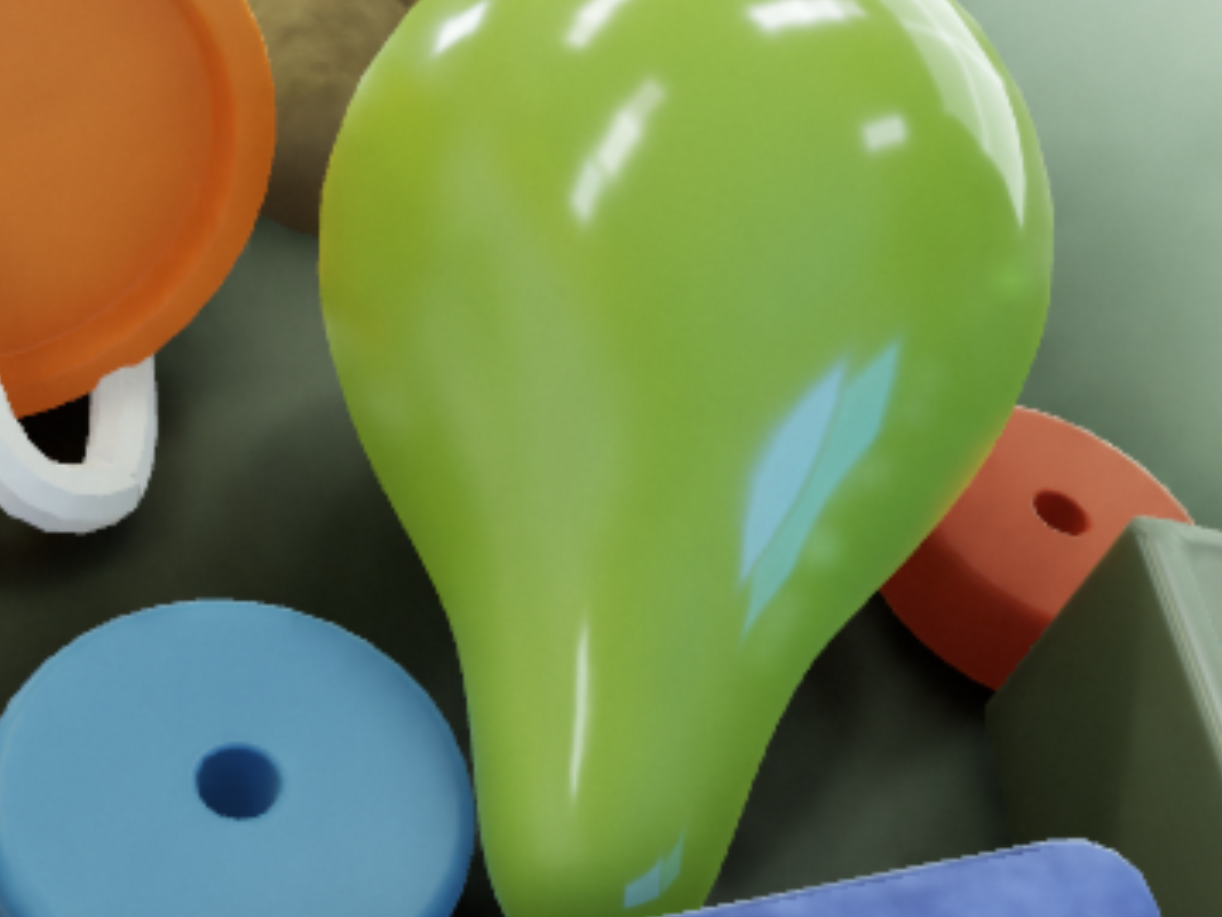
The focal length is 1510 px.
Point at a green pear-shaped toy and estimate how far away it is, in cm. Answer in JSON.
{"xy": [609, 125], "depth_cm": 10.0}
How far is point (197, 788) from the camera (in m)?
0.103
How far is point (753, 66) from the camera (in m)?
0.100
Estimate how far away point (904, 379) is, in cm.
10.4
